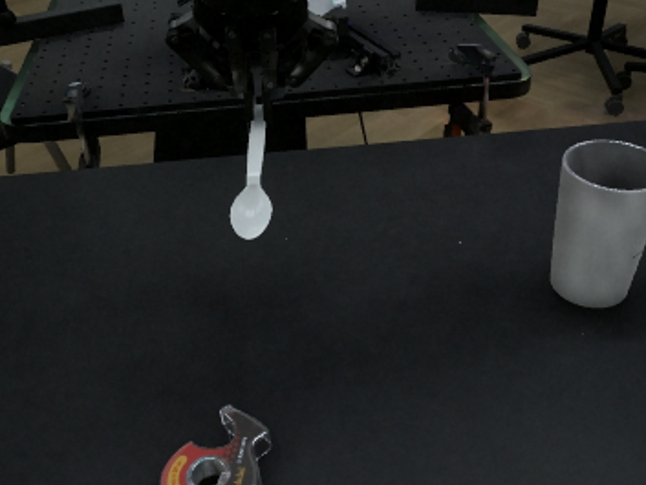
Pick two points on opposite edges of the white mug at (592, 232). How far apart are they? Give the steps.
Actual size ≈ 14.6 cm
Endpoints: (570, 301), (623, 143)
Apparent size = √((623 - 570)² + (301 - 143)²) = 167 px
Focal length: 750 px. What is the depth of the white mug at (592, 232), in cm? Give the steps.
Depth = focal length × actual size / apparent size = 750 × 14.6 / 167 = 65.6 cm
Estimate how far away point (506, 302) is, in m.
0.672
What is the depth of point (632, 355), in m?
0.617
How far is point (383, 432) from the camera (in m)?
0.555
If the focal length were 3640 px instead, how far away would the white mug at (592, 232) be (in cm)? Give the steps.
Depth = focal length × actual size / apparent size = 3640 × 14.6 / 167 = 318.2 cm
